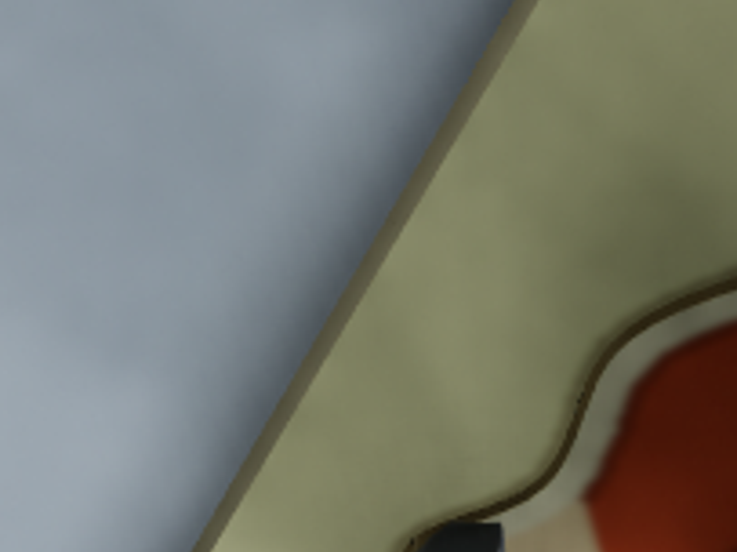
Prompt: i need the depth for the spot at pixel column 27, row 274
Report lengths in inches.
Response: 4.1 in

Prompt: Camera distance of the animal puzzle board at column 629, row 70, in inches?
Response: 3.4 in

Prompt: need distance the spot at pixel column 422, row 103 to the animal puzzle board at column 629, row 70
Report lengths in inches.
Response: 0.5 in

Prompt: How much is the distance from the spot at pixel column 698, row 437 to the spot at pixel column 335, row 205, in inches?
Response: 0.8 in

